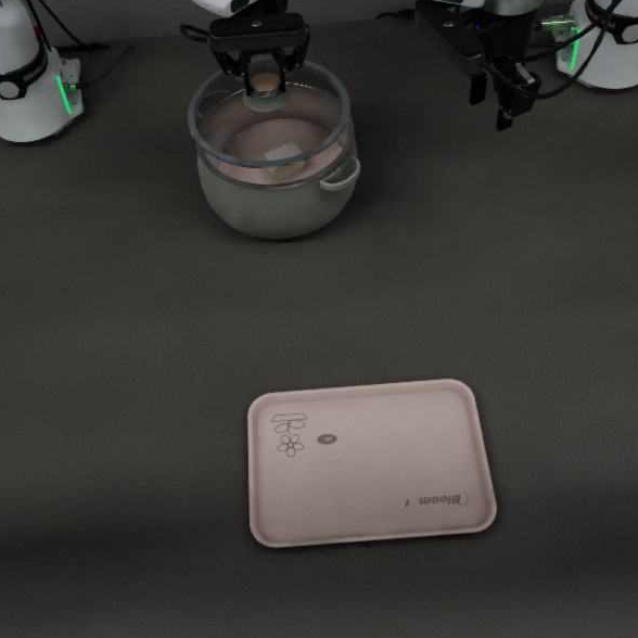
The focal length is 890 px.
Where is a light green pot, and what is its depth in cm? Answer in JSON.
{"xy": [234, 207], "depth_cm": 134.6}
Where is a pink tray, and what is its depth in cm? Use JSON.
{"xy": [386, 448], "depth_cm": 116.8}
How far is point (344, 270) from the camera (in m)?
1.365
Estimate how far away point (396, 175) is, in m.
1.486
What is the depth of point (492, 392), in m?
1.215
